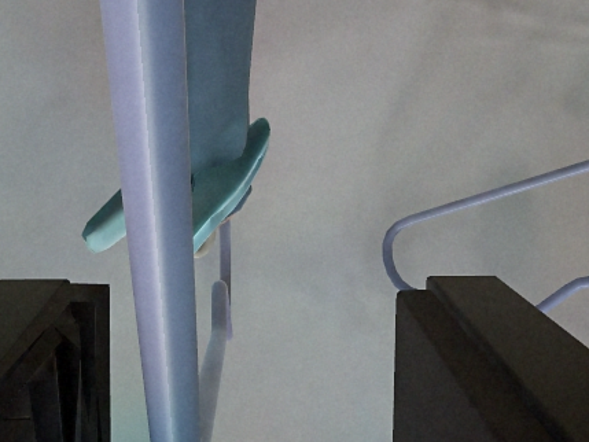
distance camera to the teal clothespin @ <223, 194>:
223 mm
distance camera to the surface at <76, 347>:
63 mm
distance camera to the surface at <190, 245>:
50 mm
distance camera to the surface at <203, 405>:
118 mm
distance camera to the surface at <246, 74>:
196 mm
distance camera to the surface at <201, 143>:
211 mm
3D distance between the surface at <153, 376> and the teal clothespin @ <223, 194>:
167 mm
